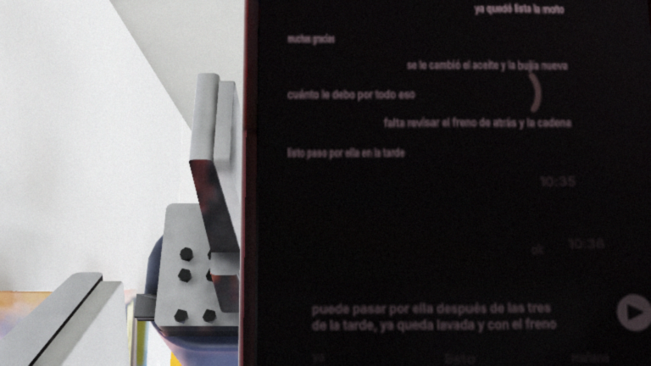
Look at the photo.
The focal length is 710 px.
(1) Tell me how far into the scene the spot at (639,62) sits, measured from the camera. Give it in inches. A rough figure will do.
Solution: Somewhere near 5 in.
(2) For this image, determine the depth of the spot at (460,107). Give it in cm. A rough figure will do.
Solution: 13 cm or so.
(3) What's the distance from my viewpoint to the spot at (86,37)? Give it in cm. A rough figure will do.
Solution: It's about 59 cm away.
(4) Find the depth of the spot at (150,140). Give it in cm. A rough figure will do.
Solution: Roughly 81 cm.
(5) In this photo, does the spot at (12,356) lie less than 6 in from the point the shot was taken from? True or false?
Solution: True.
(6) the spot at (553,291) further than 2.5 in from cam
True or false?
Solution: True.
